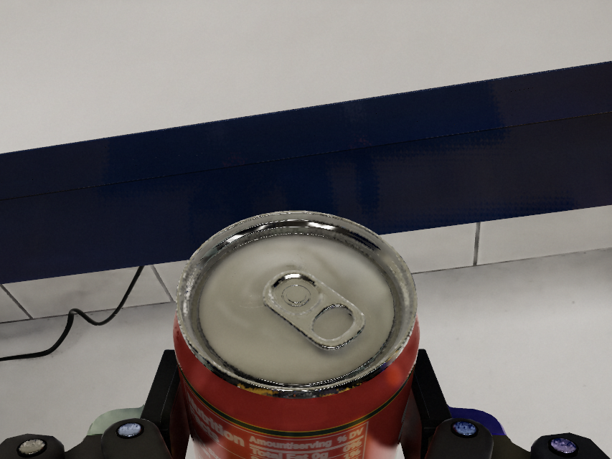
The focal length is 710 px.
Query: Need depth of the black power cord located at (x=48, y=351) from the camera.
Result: It's about 88.4 centimeters away.
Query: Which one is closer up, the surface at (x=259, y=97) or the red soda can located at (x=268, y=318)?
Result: The closer one is the red soda can located at (x=268, y=318).
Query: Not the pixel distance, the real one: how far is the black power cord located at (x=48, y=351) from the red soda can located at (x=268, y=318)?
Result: Roughly 80.6 centimeters.
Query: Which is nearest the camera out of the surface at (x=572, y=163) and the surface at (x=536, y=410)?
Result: Going with the surface at (x=572, y=163).
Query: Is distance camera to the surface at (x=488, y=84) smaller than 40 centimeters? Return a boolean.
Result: True
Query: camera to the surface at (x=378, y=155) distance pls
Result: Estimated at 23.6 centimeters.
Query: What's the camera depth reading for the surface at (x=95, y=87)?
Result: 23.7 centimeters.
